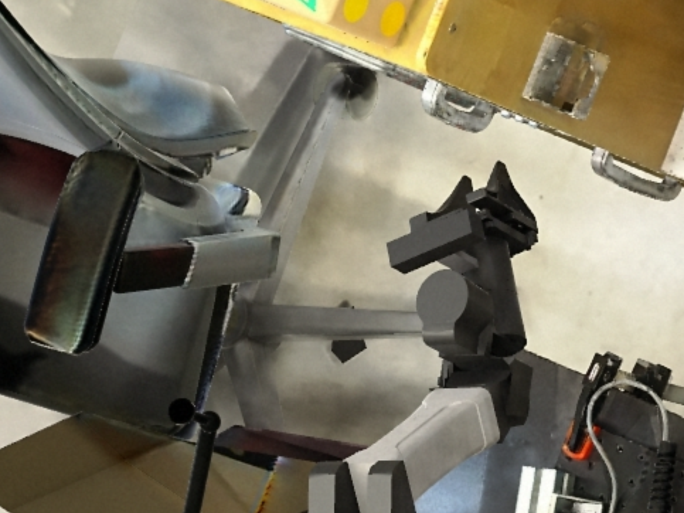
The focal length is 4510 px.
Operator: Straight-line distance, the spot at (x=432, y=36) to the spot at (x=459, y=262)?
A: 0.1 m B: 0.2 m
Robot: B: 0.2 m
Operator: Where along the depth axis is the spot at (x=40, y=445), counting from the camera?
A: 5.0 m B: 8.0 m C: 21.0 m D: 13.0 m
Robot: A: 5.0 m
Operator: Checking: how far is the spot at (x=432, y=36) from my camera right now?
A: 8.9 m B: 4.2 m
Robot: B: 4.2 m
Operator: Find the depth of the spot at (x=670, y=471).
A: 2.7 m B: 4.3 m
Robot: B: 4.3 m
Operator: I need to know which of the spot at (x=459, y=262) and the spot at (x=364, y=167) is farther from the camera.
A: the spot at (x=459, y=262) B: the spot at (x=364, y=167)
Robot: B: the spot at (x=364, y=167)
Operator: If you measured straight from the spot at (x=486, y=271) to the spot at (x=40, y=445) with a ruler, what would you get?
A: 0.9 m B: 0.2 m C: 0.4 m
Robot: A: 0.9 m
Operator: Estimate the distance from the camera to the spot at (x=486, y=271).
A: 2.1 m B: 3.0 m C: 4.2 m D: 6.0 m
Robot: C: 4.2 m
